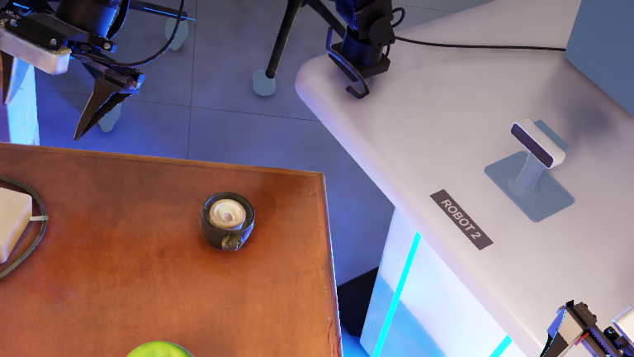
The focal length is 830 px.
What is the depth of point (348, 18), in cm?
116.3
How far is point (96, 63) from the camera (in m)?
0.890
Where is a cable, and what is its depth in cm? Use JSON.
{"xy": [11, 268], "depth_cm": 88.4}
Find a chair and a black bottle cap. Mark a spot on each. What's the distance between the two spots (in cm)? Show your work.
Chair: pixel (261, 83), depth ≈ 226.3 cm
Black bottle cap: pixel (218, 229), depth ≈ 93.6 cm
Difference across the image ≈ 31.6 cm
Depth difference = 226.3 − 93.6 = 132.7 cm
Straight-line distance = √(difference across the image² + depth difference²) = √(31.6² + 132.7²) = 136.4 cm
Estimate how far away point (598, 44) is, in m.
1.316
